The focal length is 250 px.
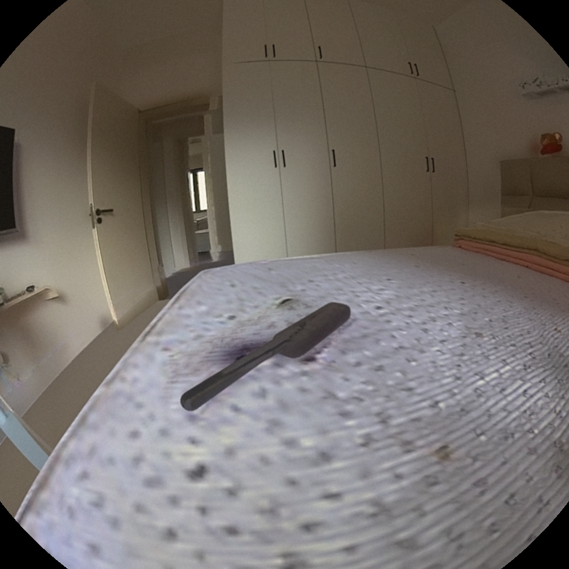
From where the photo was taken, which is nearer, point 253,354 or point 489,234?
point 253,354

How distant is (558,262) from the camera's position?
0.534 m

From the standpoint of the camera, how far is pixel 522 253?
72.4 cm

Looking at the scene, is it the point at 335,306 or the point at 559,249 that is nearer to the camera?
the point at 335,306

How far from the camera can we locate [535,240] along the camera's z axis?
0.649 metres

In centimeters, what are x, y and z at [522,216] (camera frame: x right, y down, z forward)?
(115.5, -32.8, 76.8)

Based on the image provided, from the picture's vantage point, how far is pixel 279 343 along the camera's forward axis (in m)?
0.347

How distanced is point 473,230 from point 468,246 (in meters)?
0.099

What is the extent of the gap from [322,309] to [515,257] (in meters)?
1.049

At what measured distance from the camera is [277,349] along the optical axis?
34.2cm

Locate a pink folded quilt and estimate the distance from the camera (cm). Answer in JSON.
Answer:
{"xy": [477, 246], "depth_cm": 101.9}

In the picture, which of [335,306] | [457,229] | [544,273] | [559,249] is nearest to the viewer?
[335,306]

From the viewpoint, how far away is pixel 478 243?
1004 millimetres

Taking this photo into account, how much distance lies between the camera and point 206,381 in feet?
0.890

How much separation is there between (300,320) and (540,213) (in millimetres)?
1269

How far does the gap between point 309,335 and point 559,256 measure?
1084mm

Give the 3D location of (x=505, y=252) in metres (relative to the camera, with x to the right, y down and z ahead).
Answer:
(1.042, -0.150, 0.823)

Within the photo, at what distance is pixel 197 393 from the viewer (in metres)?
0.256
